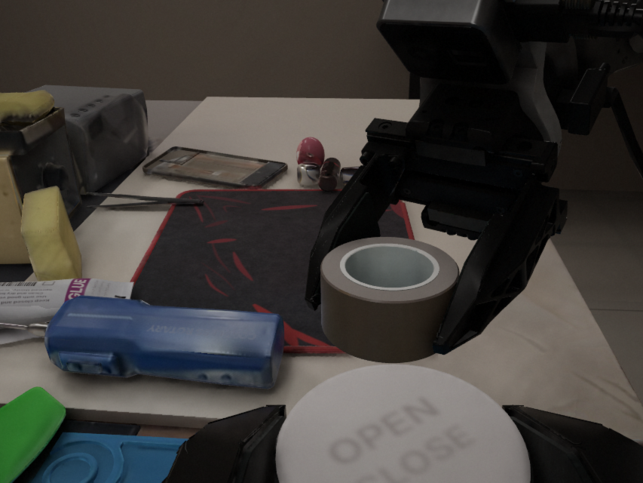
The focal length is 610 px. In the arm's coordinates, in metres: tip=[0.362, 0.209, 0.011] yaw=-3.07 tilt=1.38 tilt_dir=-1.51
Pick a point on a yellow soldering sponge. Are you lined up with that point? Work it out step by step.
Yellow soldering sponge: pixel (19, 115)
Where the gripper would land, going straight down: (390, 449)
Offset right in the image ≈ -0.248 m
Offset up in the image ≈ 0.354 m
Image right, in the arm's axes = (cos(yaw), sin(yaw)) = (cos(-3.07), sin(-3.07)) = (-0.997, -0.072)
Image up, in the arm's axes = (-sin(yaw), cos(yaw)) = (0.072, -0.997)
Move = offset right × image right + offset up × image up = -0.248 × (-0.997, -0.072) + 0.354 × (0.072, -0.997) = (0.273, -0.335) m
Goal = tip + move = (0.362, 0.209) + (0.273, -0.335) = (0.635, -0.126) m
Length of the move = √(0.273² + (-0.335)²) = 0.432 m
Lined up (within 0.02 m)? 0.432 ≥ 0.02, so no
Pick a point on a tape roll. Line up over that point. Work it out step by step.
Tape roll: pixel (411, 301)
Where the gripper would land, going straight down: (390, 449)
Offset right in the image ≈ 0.013 m
Offset up in the image ≈ 0.092 m
Image right, in the arm's axes = (cos(yaw), sin(yaw)) = (cos(-3.07), sin(-3.07)) = (-0.997, -0.072)
Image up, in the arm's axes = (-sin(yaw), cos(yaw)) = (0.072, -0.997)
Move = offset right × image right + offset up × image up = 0.013 × (-0.997, -0.072) + 0.092 × (0.072, -0.997) = (-0.006, -0.093) m
Goal = tip + move = (0.362, 0.209) + (-0.006, -0.093) = (0.356, 0.116) m
Length of the move = √((-0.006)² + (-0.093)²) = 0.093 m
Already lined up (within 0.02 m)? 0.093 ≥ 0.02, so no
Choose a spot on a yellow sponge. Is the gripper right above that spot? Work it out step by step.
Yellow sponge: pixel (41, 226)
Where the gripper would land, going straight down: (390, 449)
Offset right in the image ≈ -0.211 m
Offset up in the image ≈ 0.282 m
Image right, in the arm's axes = (cos(yaw), sin(yaw)) = (cos(-3.07), sin(-3.07)) = (-0.997, -0.072)
Image up, in the arm's axes = (-sin(yaw), cos(yaw)) = (0.072, -0.997)
Move = offset right × image right + offset up × image up = -0.211 × (-0.997, -0.072) + 0.282 × (0.072, -0.997) = (0.231, -0.266) m
Goal = tip + move = (0.362, 0.209) + (0.231, -0.266) = (0.593, -0.057) m
Length of the move = √(0.231² + (-0.266)²) = 0.352 m
Lined up (within 0.02 m)? 0.352 ≥ 0.02, so no
